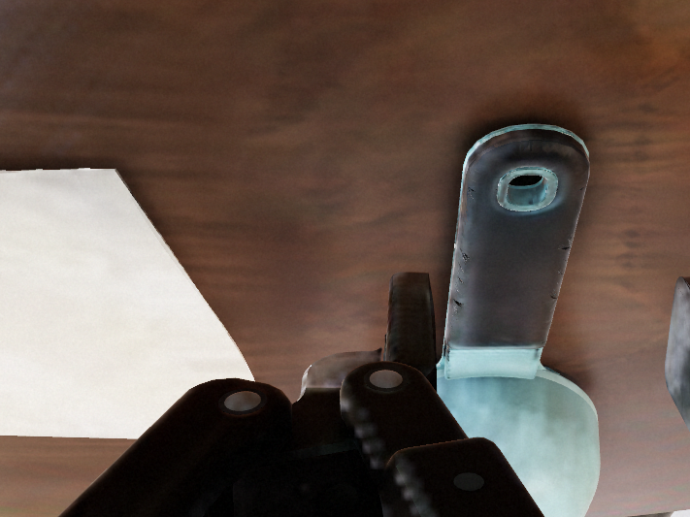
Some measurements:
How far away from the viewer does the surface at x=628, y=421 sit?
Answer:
26.3 centimetres
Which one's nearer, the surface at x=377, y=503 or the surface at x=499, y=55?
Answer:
the surface at x=377, y=503
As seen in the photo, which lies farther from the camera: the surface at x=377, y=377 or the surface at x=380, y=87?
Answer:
the surface at x=380, y=87
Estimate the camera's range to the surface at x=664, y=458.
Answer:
28.4 centimetres
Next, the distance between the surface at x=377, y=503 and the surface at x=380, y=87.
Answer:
7.1 centimetres
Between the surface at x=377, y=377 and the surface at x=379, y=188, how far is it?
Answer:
6.7 centimetres
